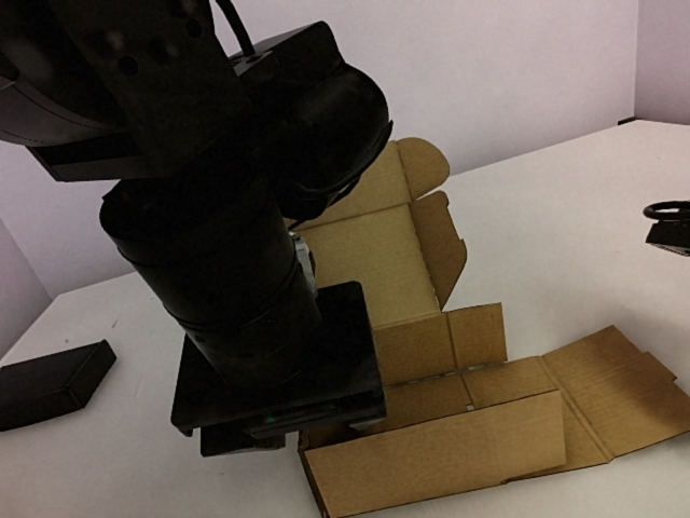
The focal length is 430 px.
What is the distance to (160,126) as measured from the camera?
10.8 centimetres

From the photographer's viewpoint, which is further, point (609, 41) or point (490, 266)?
point (609, 41)

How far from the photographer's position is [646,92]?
82.5 cm

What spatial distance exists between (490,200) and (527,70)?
30.8cm

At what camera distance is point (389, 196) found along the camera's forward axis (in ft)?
1.223

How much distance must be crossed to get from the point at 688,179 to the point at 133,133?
66.5 centimetres

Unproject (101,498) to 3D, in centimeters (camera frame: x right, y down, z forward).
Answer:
(-18.2, 17.8, 32.4)

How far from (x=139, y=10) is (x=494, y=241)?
1.609ft

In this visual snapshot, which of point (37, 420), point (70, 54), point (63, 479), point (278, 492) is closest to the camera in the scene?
point (70, 54)

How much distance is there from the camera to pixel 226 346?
0.563 ft

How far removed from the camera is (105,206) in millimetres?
150

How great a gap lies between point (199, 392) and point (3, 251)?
26.33 inches

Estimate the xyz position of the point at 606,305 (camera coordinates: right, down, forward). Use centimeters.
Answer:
(22.7, 4.1, 37.7)

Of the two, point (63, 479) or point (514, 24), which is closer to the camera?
point (63, 479)

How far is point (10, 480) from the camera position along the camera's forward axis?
1.197ft

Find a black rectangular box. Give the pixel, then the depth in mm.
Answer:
[35, 394], 425 mm

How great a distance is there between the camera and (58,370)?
0.453 m

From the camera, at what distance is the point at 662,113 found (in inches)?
31.75
